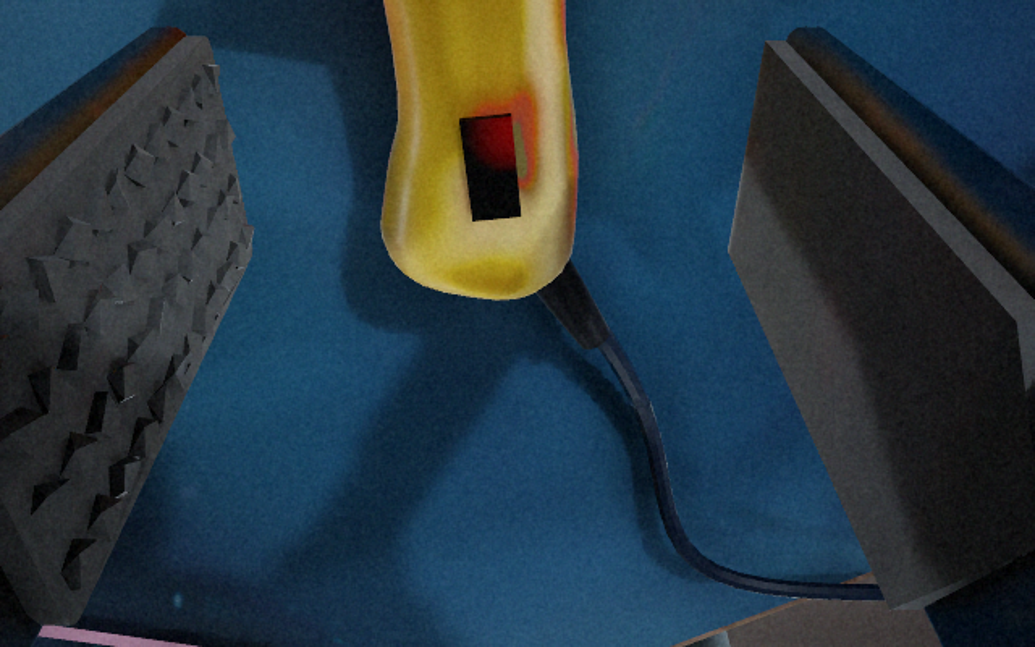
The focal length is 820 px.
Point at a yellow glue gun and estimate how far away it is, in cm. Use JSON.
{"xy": [471, 151], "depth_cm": 11.1}
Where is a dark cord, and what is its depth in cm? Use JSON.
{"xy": [725, 578], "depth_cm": 18.3}
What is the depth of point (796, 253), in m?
0.07
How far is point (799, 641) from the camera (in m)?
1.46
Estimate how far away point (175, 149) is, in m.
0.07
